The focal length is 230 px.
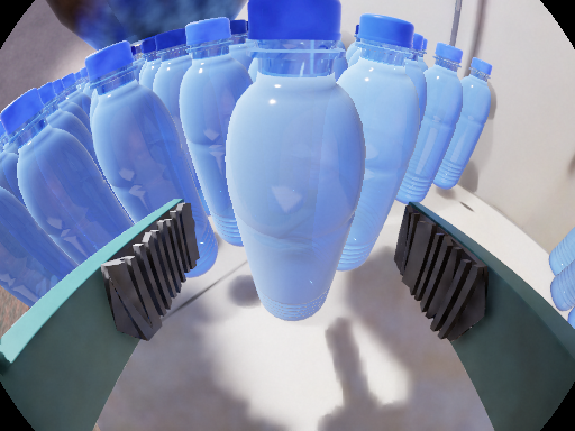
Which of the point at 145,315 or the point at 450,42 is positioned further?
the point at 450,42

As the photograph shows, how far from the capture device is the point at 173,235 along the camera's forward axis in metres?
0.063

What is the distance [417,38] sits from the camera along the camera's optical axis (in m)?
0.120

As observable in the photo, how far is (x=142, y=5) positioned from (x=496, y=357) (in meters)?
0.284

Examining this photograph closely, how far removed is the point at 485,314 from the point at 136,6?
0.279 meters

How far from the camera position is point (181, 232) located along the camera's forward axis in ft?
0.224

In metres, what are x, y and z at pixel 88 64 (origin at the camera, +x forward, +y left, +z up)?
(0.066, 0.102, 0.077)

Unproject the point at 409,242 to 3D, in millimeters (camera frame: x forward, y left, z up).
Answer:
(67, -40, -9)

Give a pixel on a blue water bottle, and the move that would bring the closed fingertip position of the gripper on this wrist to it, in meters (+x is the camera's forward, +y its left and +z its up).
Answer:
[279, 189], offset (-0.011, 0.006, 0.014)

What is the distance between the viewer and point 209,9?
15.4 cm

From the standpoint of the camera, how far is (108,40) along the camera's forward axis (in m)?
0.133

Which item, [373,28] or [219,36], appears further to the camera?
[219,36]

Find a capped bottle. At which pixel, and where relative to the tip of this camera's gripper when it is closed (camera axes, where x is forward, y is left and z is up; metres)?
[82,203], offset (0.014, 0.120, 0.013)

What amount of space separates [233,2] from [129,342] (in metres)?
0.292

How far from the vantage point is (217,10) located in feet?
0.531

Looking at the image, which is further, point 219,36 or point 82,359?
point 219,36

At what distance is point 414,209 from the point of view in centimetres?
7.0

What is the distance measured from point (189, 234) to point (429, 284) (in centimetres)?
7.8

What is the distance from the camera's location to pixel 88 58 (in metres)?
0.064
